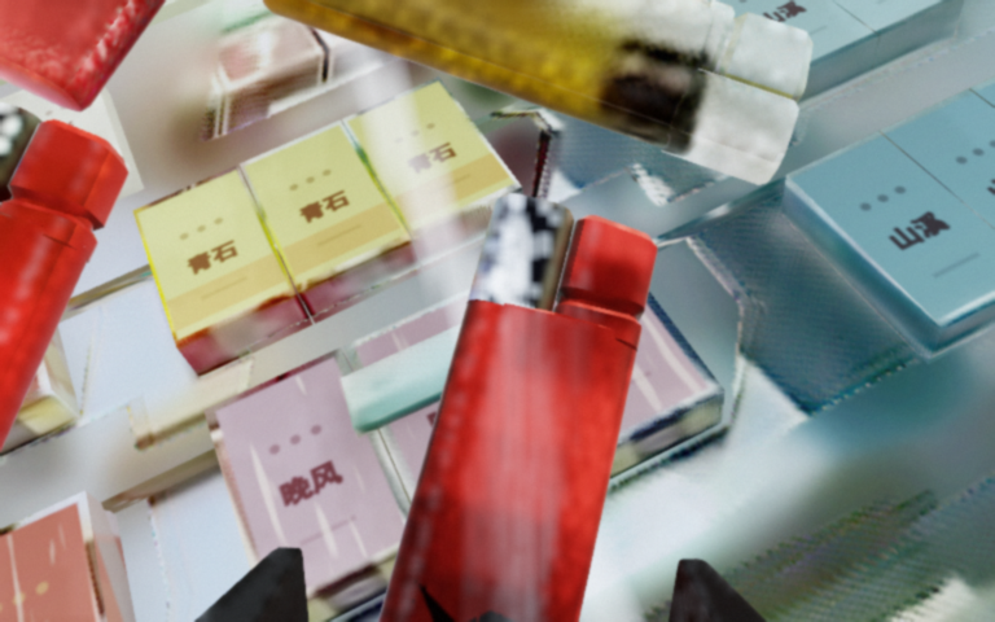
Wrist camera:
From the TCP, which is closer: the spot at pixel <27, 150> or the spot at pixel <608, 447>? the spot at pixel <608, 447>
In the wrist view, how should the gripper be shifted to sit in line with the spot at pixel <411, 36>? 0.012 metres left, 0.055 metres up
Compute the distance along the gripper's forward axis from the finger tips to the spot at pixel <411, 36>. 0.053 metres
